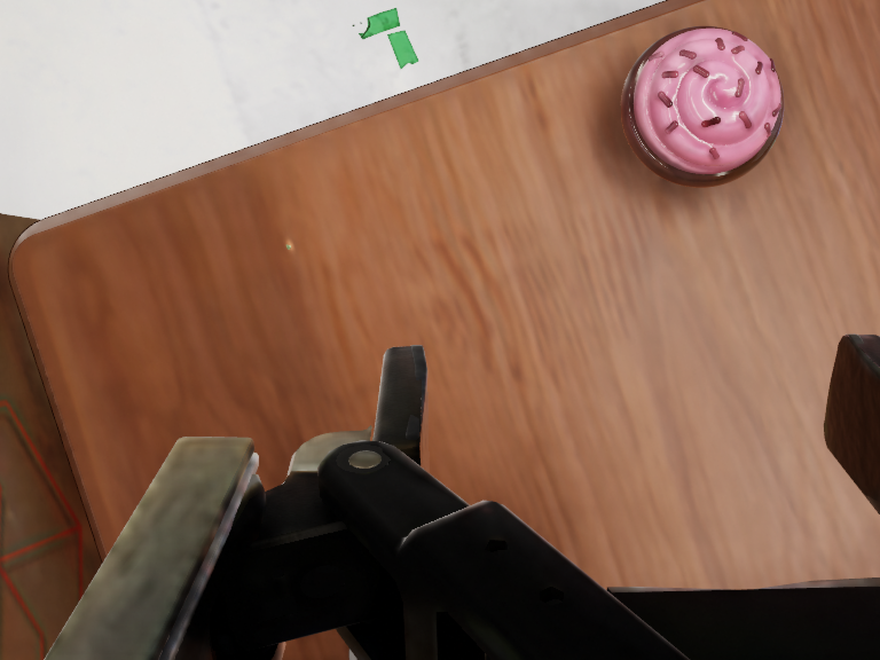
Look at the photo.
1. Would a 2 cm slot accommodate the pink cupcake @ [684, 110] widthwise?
No.
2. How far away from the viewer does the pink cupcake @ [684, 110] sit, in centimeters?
27.1 cm.
